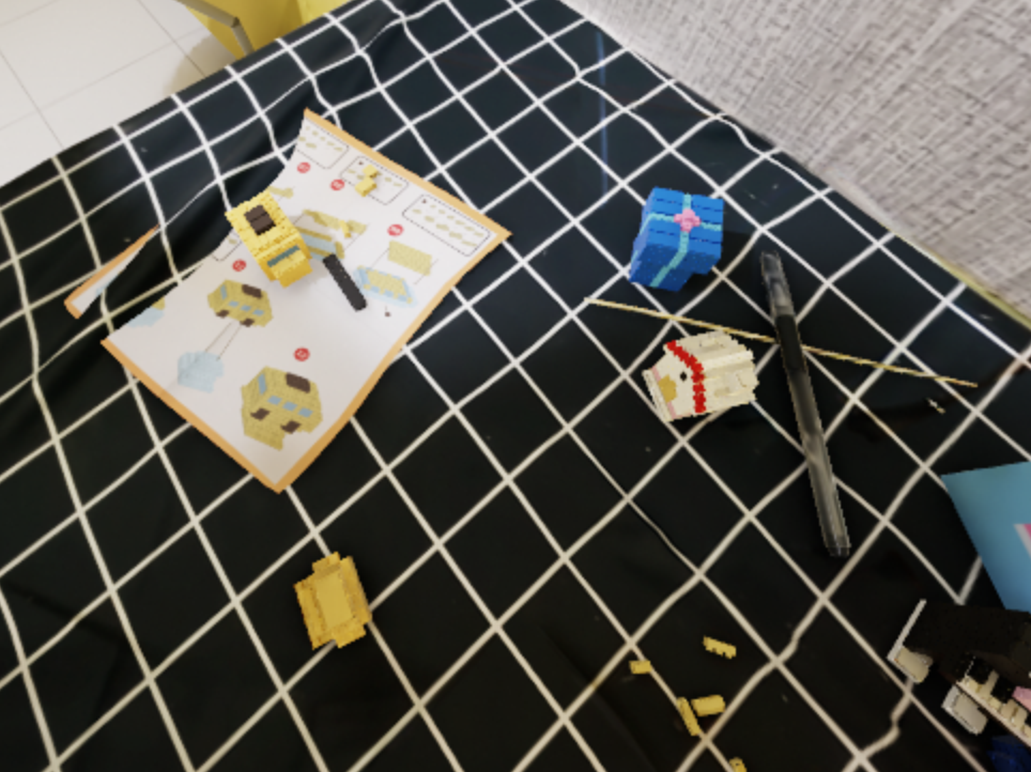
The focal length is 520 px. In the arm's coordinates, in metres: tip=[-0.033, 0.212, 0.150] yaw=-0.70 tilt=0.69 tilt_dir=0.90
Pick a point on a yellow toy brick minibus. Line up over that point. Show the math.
Yellow toy brick minibus: pixel (291, 266)
Going straight down, the gripper lands at: (466, 633)
Error right in the picture ≈ -0.092 m
Error up in the picture ≈ 0.176 m
Picture right, in the arm's axes = (cos(yaw), sin(yaw)) = (cos(-0.70), sin(-0.70)) = (0.765, -0.644)
Picture up, in the arm's axes = (-sin(yaw), cos(yaw)) = (0.644, 0.765)
Move = error right × picture right + error up × picture up = -0.092 × (0.765, -0.644) + 0.176 × (0.644, 0.765) = (0.043, 0.194) m
Goal = tip + move = (-0.033, 0.212) + (0.043, 0.194) = (0.010, 0.406) m
Distance to move = √(0.043² + 0.194²) = 0.199 m
Lined up already (within 0.02 m)? 0.199 ≥ 0.02, so no
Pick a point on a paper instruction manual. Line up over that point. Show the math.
Paper instruction manual: pixel (242, 336)
Going straight down, the gripper lands at: (466, 633)
Error right in the picture ≈ -0.121 m
Error up in the picture ≈ 0.142 m
Picture right, in the arm's axes = (cos(yaw), sin(yaw)) = (cos(-0.70), sin(-0.70)) = (0.765, -0.644)
Picture up, in the arm's axes = (-sin(yaw), cos(yaw)) = (0.644, 0.765)
Move = error right × picture right + error up × picture up = -0.121 × (0.765, -0.644) + 0.142 × (0.644, 0.765) = (-0.001, 0.187) m
Goal = tip + move = (-0.033, 0.212) + (-0.001, 0.187) = (-0.034, 0.399) m
Distance to move = √((-0.001)² + 0.187²) = 0.187 m
Lined up already (within 0.02 m)? 0.187 ≥ 0.02, so no
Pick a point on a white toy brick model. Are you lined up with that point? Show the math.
White toy brick model: pixel (691, 371)
Going straight down, the gripper lands at: (466, 633)
Error right in the picture ≈ 0.102 m
Error up in the picture ≈ 0.106 m
Picture right, in the arm's axes = (cos(yaw), sin(yaw)) = (cos(-0.70), sin(-0.70)) = (0.765, -0.644)
Picture up, in the arm's axes = (-sin(yaw), cos(yaw)) = (0.644, 0.765)
Move = error right × picture right + error up × picture up = 0.102 × (0.765, -0.644) + 0.106 × (0.644, 0.765) = (0.146, 0.015) m
Goal = tip + move = (-0.033, 0.212) + (0.146, 0.015) = (0.113, 0.227) m
Distance to move = √(0.146² + 0.015²) = 0.147 m
Lined up (within 0.02 m)? 0.147 ≥ 0.02, so no
